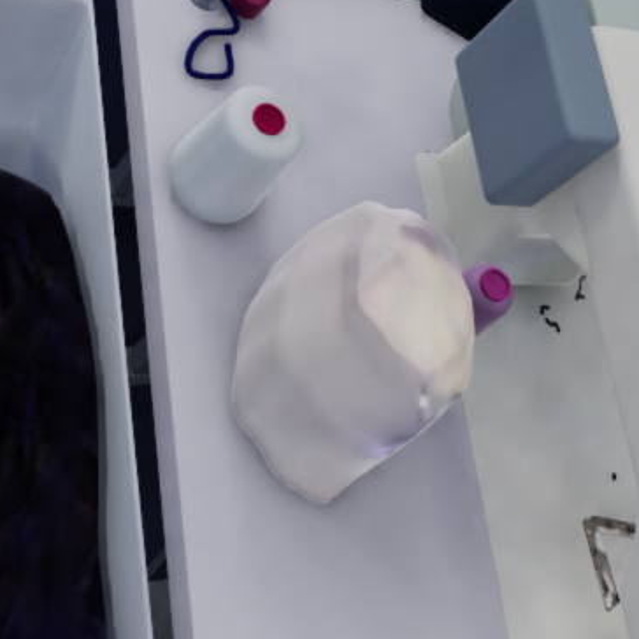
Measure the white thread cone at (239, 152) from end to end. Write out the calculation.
Actual size ≈ 12.0 cm
Endpoints: (185, 207), (290, 102)
Size in the image = √((290 − 185)² + (207 − 102)²) = 148 px
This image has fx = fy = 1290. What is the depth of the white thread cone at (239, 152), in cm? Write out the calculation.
Depth = focal length × actual size / size in the image = 1290 × 12.0 / 148 = 104.6 cm
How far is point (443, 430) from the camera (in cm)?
105.3
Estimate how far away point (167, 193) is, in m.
1.015
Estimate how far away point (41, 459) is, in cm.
93.3
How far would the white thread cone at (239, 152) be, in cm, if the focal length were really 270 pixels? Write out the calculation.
Depth = focal length × actual size / size in the image = 270 × 12.0 / 148 = 21.9 cm
